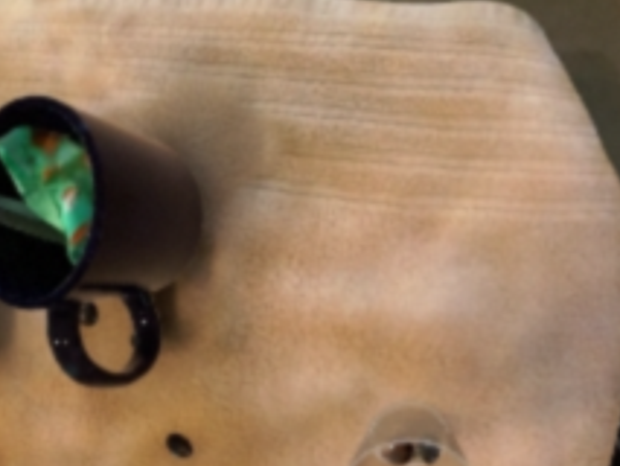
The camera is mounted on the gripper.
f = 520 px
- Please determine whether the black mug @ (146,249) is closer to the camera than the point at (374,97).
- yes
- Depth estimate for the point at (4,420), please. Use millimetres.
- It's 296 mm away.
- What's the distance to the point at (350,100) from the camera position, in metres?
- 0.249 m.
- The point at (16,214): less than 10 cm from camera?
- no
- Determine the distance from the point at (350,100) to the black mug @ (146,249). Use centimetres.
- Around 12.0 cm, point to point.
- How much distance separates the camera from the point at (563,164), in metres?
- I'd say 0.227 m.
